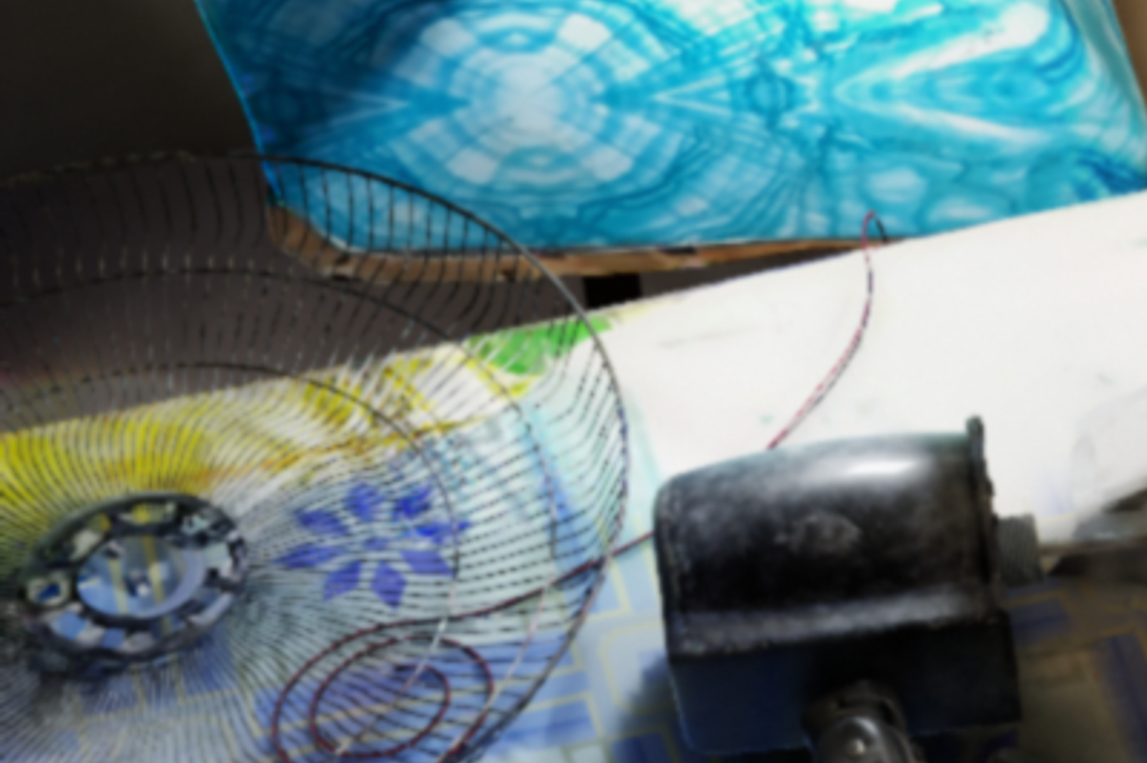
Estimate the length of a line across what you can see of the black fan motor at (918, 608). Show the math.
True span ≈ 14.1 cm
Opposite edges: (897, 433), (934, 731)
Span in the image = √((934 - 897)² + (731 - 433)²) = 300 px
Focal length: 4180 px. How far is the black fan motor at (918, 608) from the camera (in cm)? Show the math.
Depth = focal length · true span / span in the image = 4180 · 14.1 / 300 = 196.5 cm
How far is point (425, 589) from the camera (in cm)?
207.6
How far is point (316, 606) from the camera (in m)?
2.071
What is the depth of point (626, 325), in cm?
219.5
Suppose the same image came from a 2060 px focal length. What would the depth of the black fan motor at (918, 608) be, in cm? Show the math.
Depth = focal length · true span / span in the image = 2060 · 14.1 / 300 = 96.8 cm
